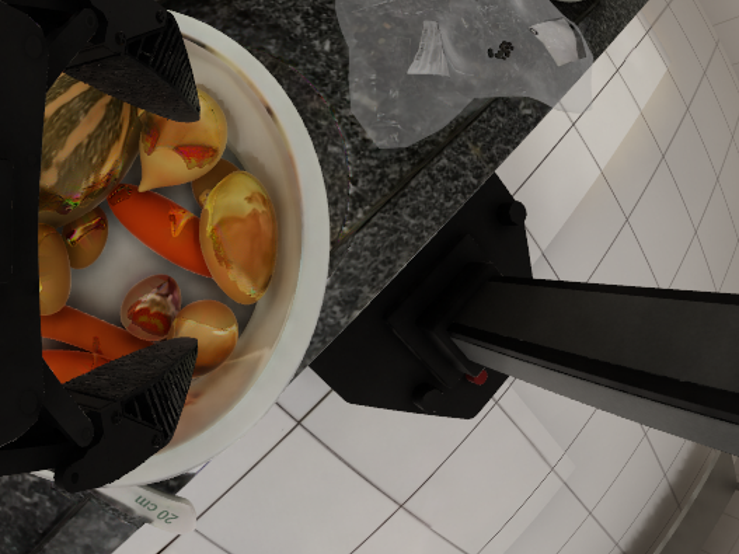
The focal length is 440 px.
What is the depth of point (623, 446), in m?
1.55
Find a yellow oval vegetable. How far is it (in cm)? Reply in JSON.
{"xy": [247, 219], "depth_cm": 22.8}
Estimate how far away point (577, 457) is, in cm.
143.9
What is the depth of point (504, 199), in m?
0.94
